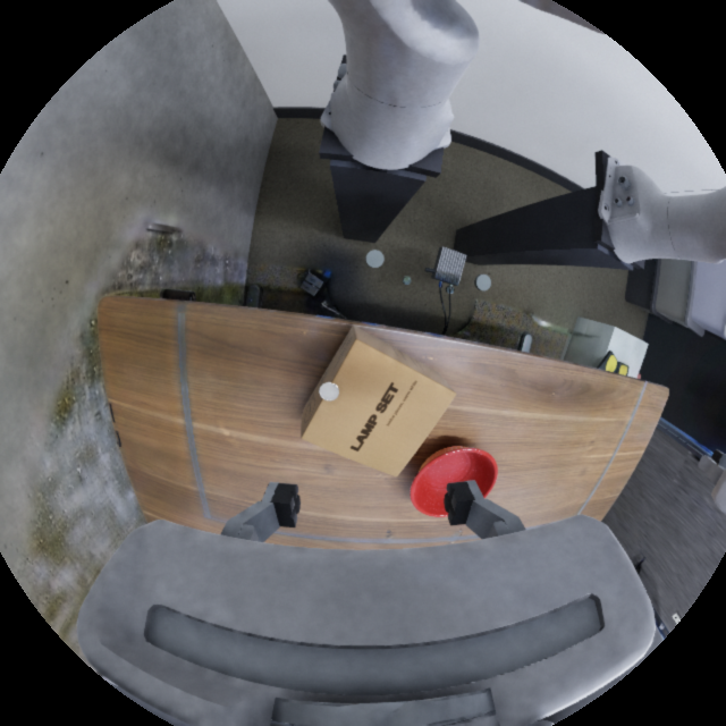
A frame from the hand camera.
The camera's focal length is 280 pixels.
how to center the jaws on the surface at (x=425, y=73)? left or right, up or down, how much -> 1.7 in to the right; 11.0 in up
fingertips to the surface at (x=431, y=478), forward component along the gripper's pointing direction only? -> 11.9 in
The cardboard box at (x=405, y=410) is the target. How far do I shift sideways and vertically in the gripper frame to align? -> 1.9 in to the right; 2.1 in down
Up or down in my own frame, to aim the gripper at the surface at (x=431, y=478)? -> down
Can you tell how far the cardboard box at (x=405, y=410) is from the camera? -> 13.8 in
